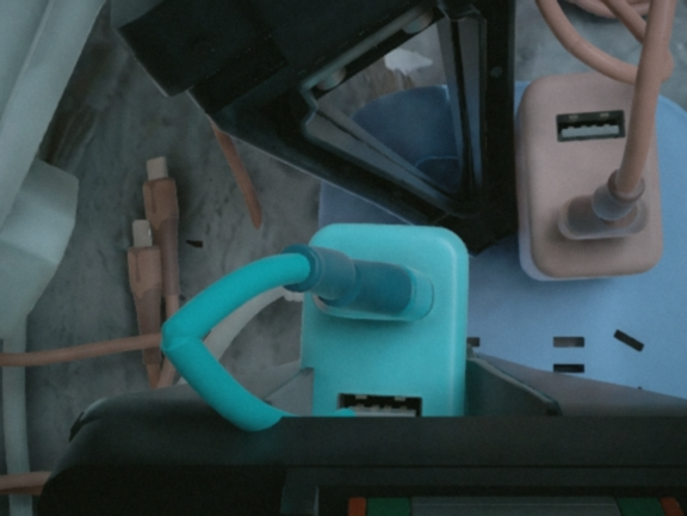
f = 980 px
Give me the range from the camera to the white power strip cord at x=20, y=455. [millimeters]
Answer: 277
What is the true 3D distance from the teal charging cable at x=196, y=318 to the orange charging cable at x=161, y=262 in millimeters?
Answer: 183
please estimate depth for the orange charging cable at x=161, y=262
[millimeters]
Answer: 271
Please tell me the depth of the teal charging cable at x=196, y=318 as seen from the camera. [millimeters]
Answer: 92
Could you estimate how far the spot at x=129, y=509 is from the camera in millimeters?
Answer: 96
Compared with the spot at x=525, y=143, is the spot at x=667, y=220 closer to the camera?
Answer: No.
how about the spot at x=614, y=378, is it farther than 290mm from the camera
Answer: No.
